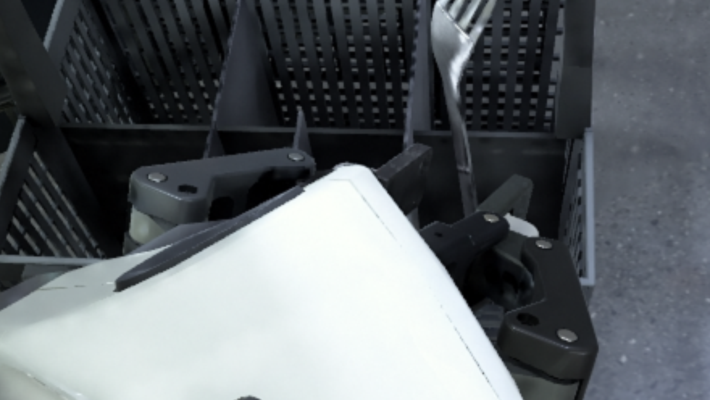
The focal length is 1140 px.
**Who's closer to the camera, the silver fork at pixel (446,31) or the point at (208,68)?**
The silver fork at pixel (446,31) is nearer.

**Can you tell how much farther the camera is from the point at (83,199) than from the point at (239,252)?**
The point at (83,199) is farther by 12.7 inches.

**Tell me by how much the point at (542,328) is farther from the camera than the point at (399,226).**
4.1 inches more distance.

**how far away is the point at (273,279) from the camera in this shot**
I'd say 6.4 inches.

